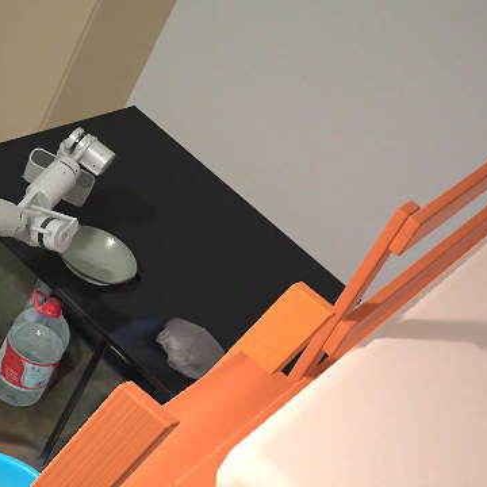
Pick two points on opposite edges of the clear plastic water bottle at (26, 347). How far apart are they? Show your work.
Physical span ≈ 16.5 cm
Edges: (5, 337), (57, 363)
Span in pixels = sqrt((57 - 5)^2 + (363 - 337)^2) = 58 px
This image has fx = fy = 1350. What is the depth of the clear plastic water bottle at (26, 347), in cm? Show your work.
Distance from the camera = focal length * physical span / span in pixels = 1350 * 16.5 / 58 = 384.1 cm
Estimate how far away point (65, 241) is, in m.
2.871
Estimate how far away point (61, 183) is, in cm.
297.2
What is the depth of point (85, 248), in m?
3.324
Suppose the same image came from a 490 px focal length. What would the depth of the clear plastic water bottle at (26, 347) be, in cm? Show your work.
Distance from the camera = focal length * physical span / span in pixels = 490 * 16.5 / 58 = 139.4 cm
